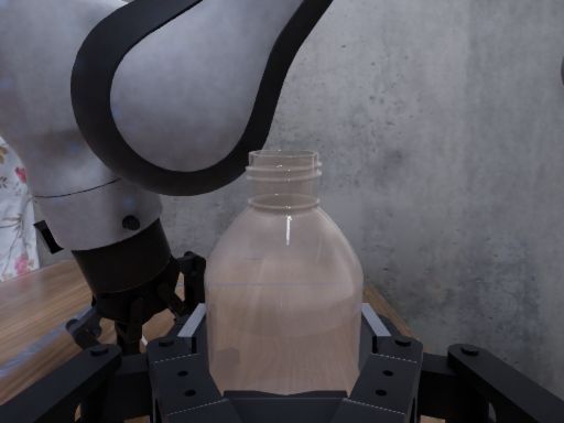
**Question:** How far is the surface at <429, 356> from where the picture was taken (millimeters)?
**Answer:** About 118 mm

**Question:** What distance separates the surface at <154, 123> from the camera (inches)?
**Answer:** About 6.7 in

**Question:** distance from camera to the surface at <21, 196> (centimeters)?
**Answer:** About 82.3 cm

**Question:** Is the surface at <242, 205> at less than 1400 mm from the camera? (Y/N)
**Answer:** Y

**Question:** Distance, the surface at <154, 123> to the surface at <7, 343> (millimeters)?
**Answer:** About 463 mm

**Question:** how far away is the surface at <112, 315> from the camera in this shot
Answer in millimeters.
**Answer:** About 325 mm

